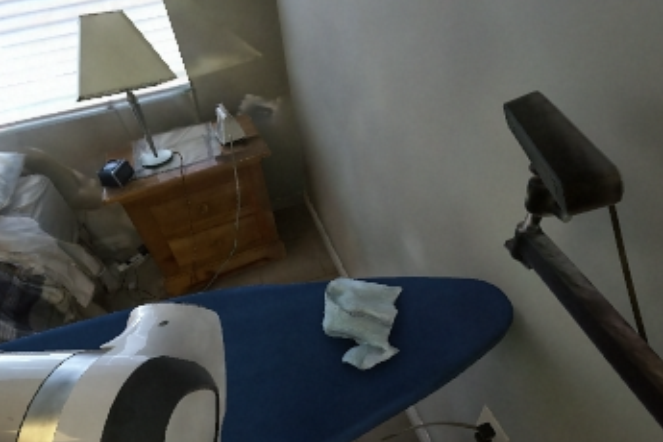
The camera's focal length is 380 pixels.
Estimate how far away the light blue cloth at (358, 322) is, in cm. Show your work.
True size ≈ 10.3 cm
Opposite edges: (323, 321), (391, 324)
Size in the image = √((391 − 323)² + (324 − 321)²) = 68 px
Distance = focal length × true size ÷ size in the image = 380 × 10.3 ÷ 68 = 57.6 cm
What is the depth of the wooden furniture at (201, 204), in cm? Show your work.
True size ≈ 38.9 cm
Opposite edges: (155, 219), (245, 191)
Size in the image = √((245 − 155)² + (219 − 191)²) = 94 px
Distance = focal length × true size ÷ size in the image = 380 × 38.9 ÷ 94 = 157.3 cm
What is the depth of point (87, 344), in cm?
63.7
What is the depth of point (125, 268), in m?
2.020
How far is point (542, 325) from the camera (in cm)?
53.7
